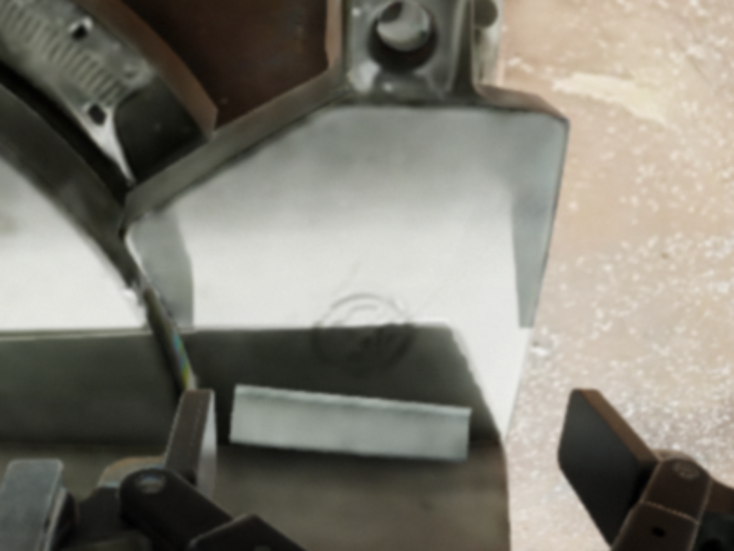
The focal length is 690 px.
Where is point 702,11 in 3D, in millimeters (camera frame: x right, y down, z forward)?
(129, -100, 229)

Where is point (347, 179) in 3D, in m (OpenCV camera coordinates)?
(-0.004, -0.022, 0.155)

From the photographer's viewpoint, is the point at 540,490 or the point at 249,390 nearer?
the point at 249,390

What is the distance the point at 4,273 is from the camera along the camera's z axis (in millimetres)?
155

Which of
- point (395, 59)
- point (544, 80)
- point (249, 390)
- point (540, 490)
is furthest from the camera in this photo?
point (540, 490)

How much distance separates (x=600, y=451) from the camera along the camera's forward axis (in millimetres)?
144

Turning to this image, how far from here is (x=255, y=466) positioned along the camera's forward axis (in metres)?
0.18

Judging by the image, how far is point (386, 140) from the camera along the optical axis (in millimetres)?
152

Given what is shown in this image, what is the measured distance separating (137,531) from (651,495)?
8.9 centimetres

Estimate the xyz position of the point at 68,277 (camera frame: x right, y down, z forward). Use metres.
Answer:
(-0.073, 0.000, 0.158)

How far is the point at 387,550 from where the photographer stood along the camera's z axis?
159 millimetres

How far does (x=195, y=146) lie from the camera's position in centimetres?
17.5

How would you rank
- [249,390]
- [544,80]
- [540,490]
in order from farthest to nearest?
[540,490] > [544,80] > [249,390]

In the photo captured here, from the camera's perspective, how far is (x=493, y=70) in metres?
0.21

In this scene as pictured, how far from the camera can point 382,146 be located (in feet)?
0.50

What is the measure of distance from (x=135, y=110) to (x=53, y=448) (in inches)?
3.92

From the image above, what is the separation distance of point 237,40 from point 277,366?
111 mm

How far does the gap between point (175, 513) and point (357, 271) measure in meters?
0.08

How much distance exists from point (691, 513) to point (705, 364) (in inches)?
9.11

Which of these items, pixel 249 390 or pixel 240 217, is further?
pixel 249 390

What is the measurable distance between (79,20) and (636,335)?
255 mm

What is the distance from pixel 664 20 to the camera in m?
0.23
